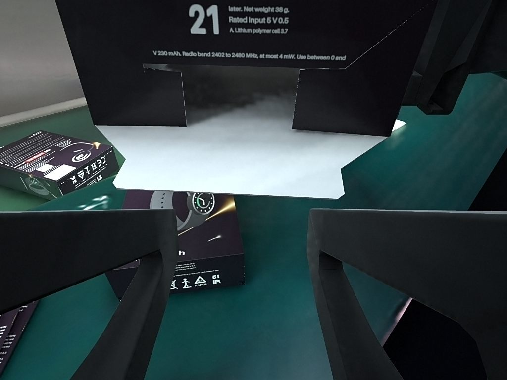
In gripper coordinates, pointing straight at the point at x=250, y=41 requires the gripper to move up.
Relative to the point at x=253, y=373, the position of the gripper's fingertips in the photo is higher.
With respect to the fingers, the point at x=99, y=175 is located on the left.
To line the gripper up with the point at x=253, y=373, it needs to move 0.3 cm right.
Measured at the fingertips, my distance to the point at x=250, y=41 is 5.4 cm.
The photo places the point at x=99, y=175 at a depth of 43.3 cm.
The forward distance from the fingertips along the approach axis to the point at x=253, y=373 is 6.9 cm.
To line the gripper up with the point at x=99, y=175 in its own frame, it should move 22.7 cm left and 7.6 cm down.
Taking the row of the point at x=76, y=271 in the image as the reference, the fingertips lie above it.
